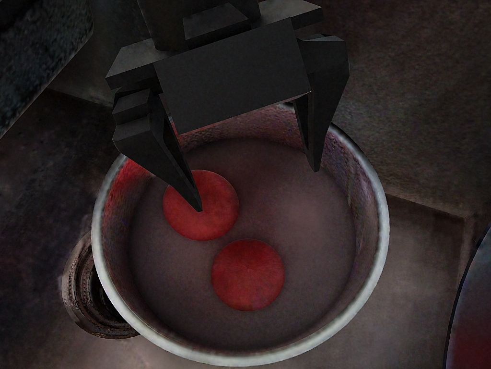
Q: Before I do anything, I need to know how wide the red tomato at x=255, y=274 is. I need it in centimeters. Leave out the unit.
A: 5.8
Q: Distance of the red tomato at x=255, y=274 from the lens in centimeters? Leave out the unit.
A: 29.4
